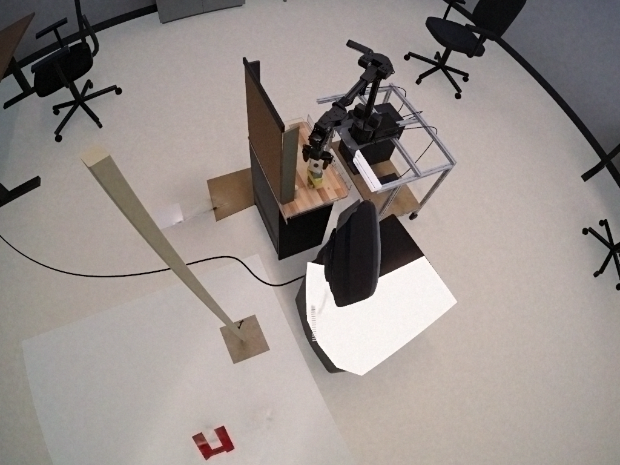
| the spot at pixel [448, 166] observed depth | 1.26 m |
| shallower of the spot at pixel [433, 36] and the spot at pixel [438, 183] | the spot at pixel [438, 183] |
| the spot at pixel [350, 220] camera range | 0.96 m |
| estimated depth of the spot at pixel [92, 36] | 1.46 m |
